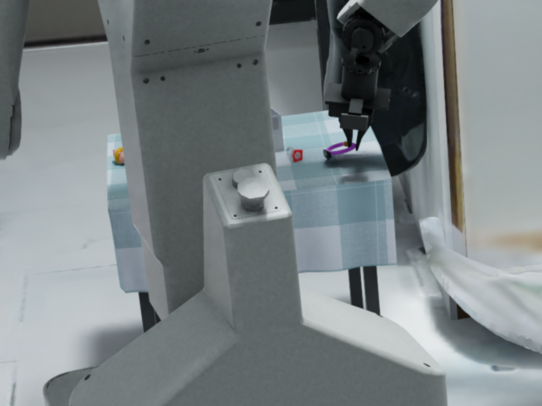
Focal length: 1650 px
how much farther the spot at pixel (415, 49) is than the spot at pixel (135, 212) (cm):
81
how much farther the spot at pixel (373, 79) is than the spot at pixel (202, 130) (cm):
44
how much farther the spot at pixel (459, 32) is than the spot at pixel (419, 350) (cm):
73
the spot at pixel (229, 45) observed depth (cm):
217
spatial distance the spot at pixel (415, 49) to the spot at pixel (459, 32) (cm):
19
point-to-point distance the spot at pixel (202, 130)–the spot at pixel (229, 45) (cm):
12
